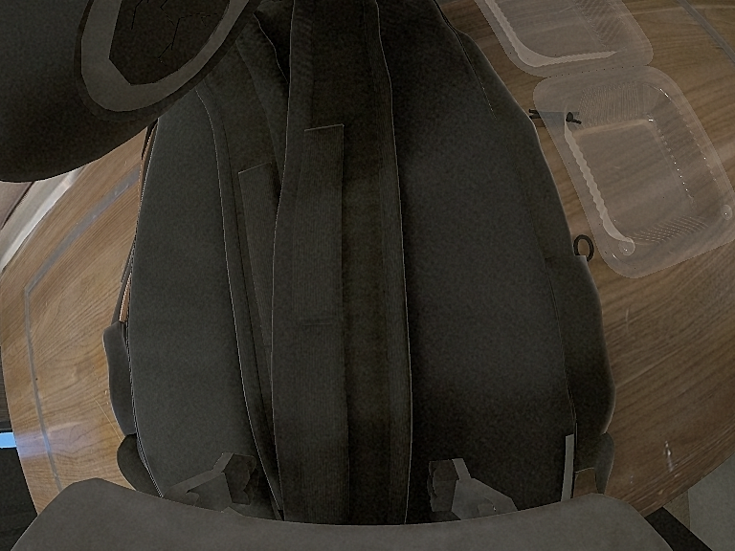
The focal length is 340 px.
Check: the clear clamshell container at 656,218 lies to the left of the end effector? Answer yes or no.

No

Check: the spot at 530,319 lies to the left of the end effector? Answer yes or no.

No

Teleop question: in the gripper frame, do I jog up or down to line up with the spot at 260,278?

Up

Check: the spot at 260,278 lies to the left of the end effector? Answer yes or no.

Yes

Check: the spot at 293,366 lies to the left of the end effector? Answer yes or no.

Yes

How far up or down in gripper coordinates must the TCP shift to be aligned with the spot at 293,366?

Up by 1.9 inches

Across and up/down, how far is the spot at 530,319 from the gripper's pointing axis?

Right by 3.5 inches and up by 2.6 inches

